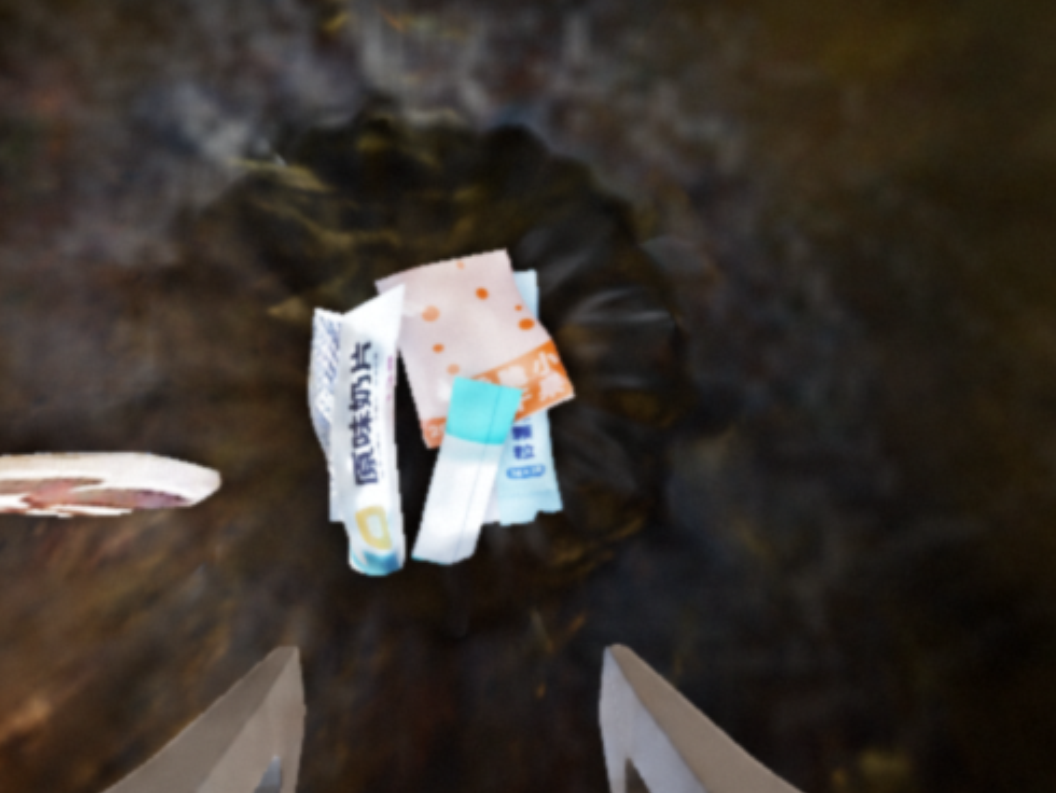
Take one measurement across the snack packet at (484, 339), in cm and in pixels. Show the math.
Real size ≈ 5.2 cm
Edges: (405, 364), (538, 323)
Size in the image = √((538 - 405)² + (364 - 323)²) = 139 px
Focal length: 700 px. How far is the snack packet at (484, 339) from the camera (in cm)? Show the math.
Distance from the camera = focal length · real size / size in the image = 700 · 5.2 / 139 = 26.2 cm
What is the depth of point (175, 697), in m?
0.22
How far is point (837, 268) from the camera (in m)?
0.18
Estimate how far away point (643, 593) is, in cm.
24.8
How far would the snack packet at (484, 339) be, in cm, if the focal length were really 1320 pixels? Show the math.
Distance from the camera = focal length · real size / size in the image = 1320 · 5.2 / 139 = 49.4 cm
